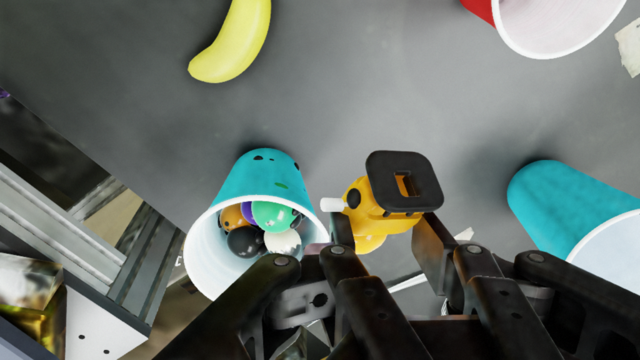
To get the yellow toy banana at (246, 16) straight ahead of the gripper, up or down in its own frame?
Up.
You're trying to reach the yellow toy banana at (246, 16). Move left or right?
Left.
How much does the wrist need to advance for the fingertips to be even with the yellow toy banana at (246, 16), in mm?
124 mm.
